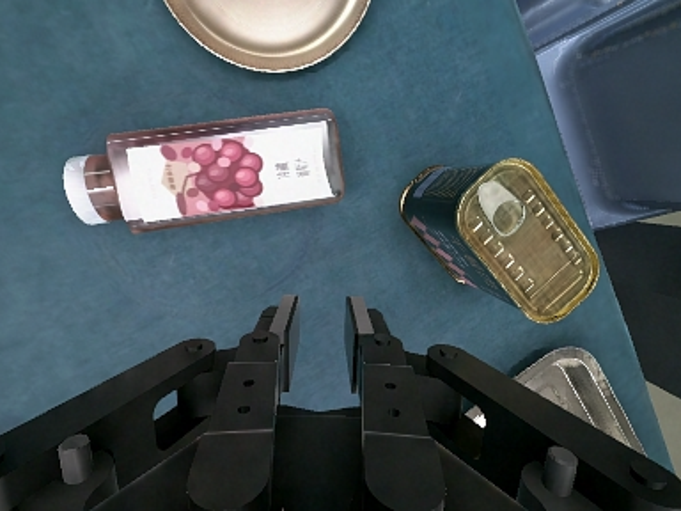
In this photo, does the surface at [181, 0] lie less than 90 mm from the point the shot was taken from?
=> No
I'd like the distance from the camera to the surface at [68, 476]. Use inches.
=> Roughly 2.7 in
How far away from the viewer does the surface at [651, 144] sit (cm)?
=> Roughly 40.0 cm
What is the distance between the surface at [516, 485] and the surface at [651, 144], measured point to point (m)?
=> Roughly 0.454 m
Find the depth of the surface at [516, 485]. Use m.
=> Roughly 0.086 m
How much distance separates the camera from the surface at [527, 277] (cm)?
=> Roughly 21.8 cm
